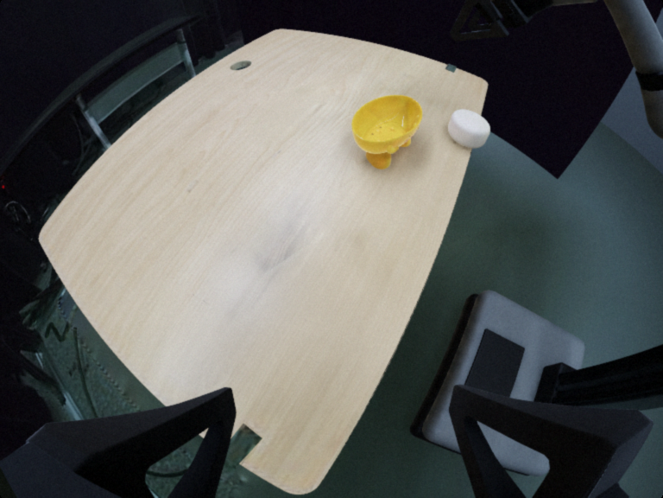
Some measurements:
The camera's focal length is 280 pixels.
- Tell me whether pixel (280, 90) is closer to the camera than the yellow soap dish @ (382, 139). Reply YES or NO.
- NO
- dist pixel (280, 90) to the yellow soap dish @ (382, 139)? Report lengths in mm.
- 239 millimeters
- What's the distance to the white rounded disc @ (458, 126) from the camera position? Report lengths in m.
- 0.366 meters
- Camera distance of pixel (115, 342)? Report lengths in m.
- 0.251 meters
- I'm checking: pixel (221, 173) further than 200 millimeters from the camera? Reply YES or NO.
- YES
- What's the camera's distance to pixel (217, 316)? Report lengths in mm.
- 271 millimeters
